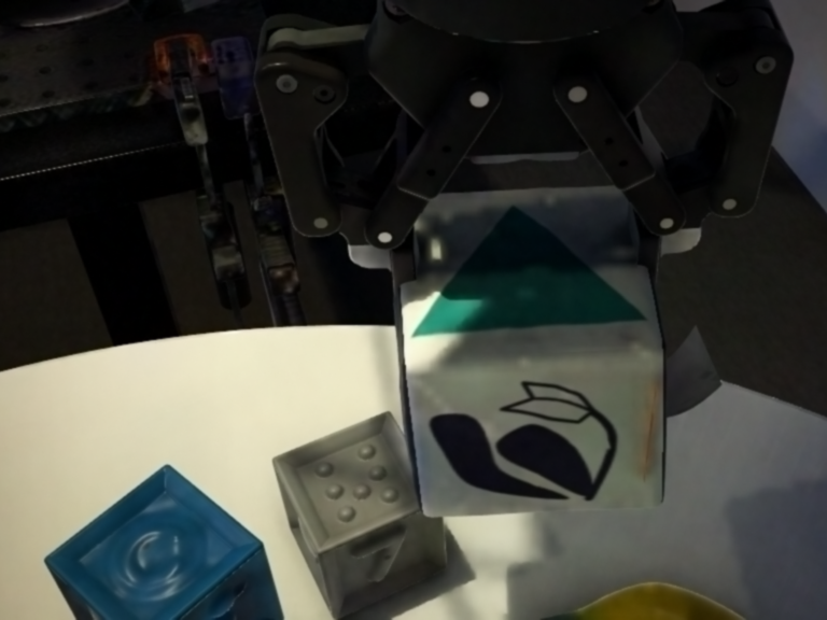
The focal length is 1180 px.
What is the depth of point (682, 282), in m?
1.689
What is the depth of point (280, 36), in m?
0.310
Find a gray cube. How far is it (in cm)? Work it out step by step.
Position in the image: (356, 553)
Edge pixels: (326, 436), (398, 590)
Size in the image = √((398 − 326)² + (590 − 436)²) = 170 px
Physical size ≈ 7.5 cm
Depth = focal length × physical size / size in the image = 1180 × 7.5 / 170 = 52.1 cm
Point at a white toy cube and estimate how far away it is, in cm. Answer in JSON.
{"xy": [530, 386], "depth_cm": 34.4}
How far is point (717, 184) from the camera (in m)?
0.338
